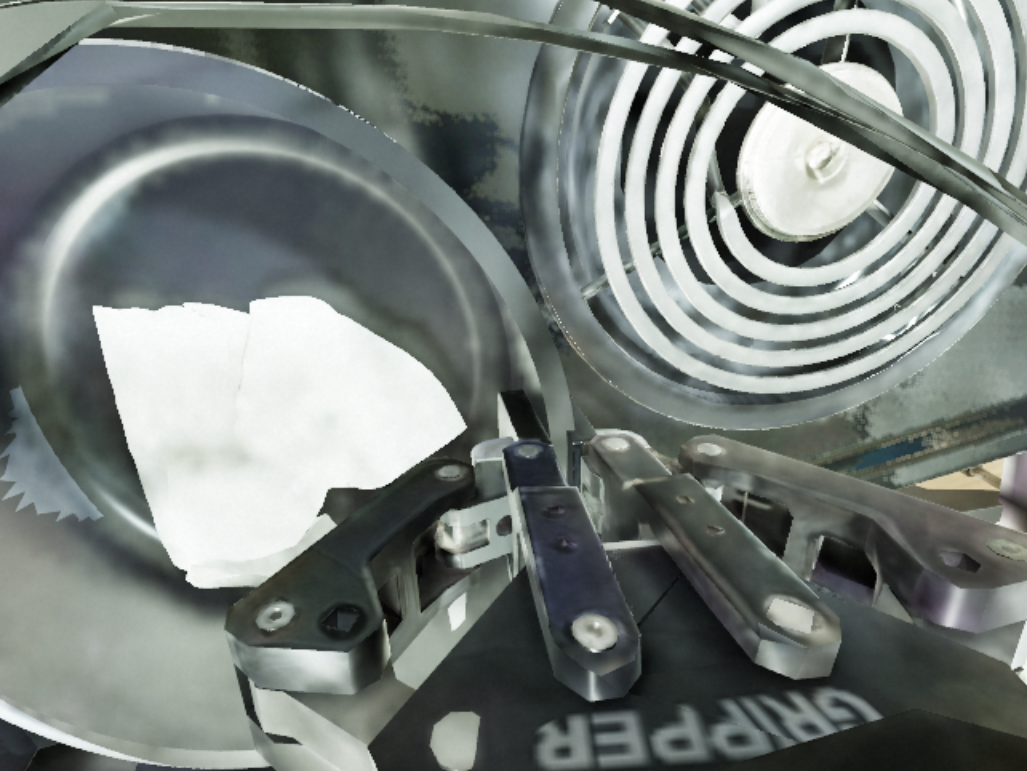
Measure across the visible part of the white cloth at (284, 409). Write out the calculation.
Actual size ~ 11.1 cm
Opposite edges: (134, 460), (420, 363)
Apparent size = sqrt((420 - 134)**2 + (460 - 363)**2) = 302 px
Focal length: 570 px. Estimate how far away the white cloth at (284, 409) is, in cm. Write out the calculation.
Depth = focal length * actual size / apparent size = 570 * 11.1 / 302 = 21.0 cm
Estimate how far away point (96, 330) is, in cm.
20.3
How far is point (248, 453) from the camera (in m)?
0.209
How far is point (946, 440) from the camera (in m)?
0.276
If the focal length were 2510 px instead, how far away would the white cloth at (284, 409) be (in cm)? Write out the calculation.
Depth = focal length * actual size / apparent size = 2510 * 11.1 / 302 = 92.3 cm
